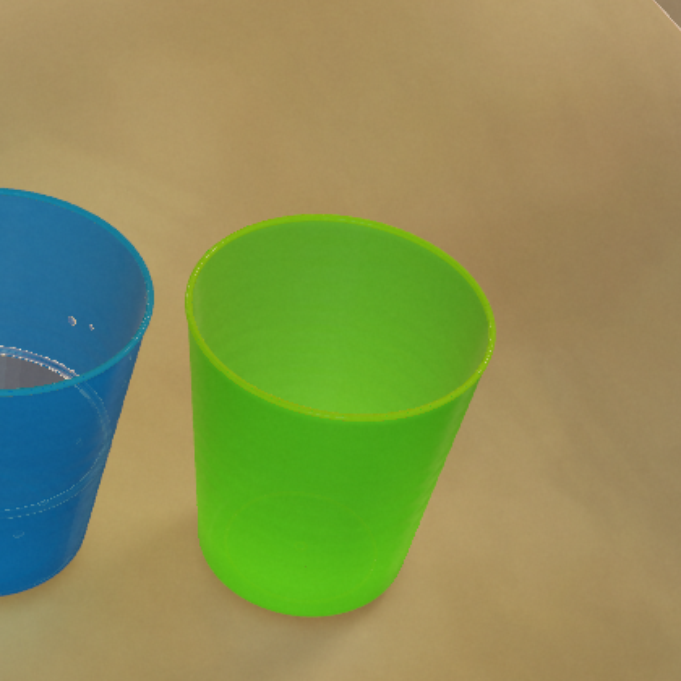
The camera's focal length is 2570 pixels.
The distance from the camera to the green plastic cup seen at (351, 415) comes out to 23.1 inches.
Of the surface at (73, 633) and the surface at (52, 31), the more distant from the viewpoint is the surface at (52, 31).
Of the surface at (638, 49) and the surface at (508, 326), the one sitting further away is the surface at (638, 49).
